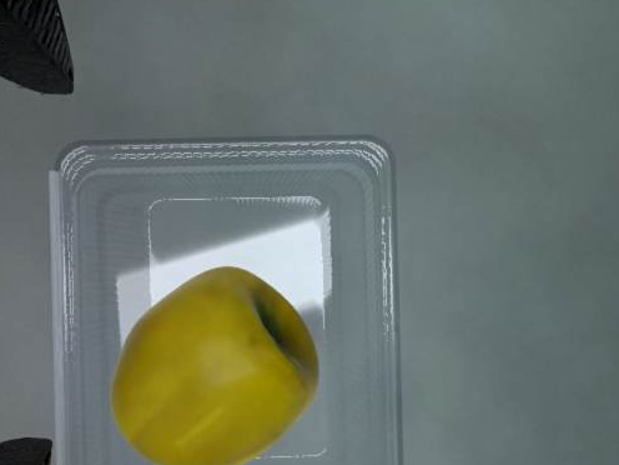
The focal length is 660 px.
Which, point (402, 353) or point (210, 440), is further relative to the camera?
point (402, 353)

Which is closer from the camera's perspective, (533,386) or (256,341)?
(256,341)

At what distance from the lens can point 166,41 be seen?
410 mm

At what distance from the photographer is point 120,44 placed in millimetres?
409

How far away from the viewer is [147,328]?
249mm

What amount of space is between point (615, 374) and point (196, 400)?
299 mm

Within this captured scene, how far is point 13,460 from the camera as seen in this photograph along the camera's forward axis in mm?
157

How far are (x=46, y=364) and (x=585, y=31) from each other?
1.303 ft

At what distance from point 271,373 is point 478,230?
221 millimetres

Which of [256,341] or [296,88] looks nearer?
[256,341]

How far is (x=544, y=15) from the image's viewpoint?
0.42 meters

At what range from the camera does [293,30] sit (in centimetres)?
41.2

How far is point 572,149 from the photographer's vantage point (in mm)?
418

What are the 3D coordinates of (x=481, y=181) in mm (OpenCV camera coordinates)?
(108, -32, 416)

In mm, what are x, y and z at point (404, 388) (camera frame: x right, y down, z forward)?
(60, 98, 414)

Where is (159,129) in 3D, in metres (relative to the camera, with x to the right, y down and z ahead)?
(-0.093, -0.064, 0.410)

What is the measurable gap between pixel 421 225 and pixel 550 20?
154mm

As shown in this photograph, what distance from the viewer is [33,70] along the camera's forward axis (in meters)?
0.17

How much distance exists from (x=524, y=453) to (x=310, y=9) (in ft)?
1.02

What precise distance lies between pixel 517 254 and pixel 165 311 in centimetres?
25.1

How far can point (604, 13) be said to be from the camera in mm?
419
